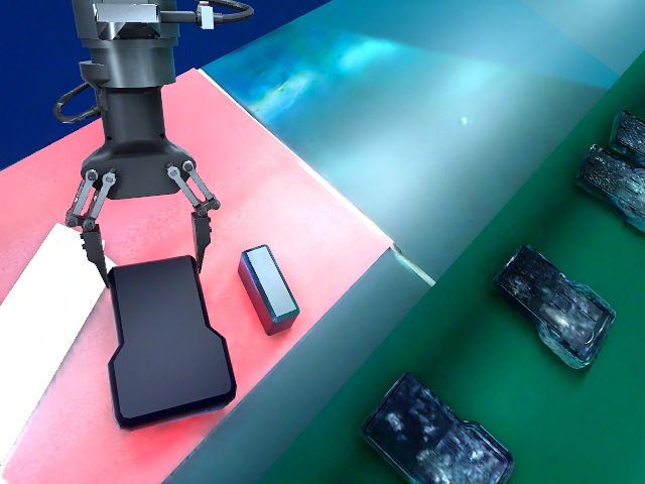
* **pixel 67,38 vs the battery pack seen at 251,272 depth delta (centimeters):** 111
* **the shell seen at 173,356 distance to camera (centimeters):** 44
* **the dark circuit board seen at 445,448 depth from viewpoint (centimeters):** 52
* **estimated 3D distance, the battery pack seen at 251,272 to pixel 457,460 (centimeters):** 28
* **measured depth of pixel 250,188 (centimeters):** 64
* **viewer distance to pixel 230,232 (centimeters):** 60
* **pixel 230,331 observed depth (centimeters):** 54
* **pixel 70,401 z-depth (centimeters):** 48
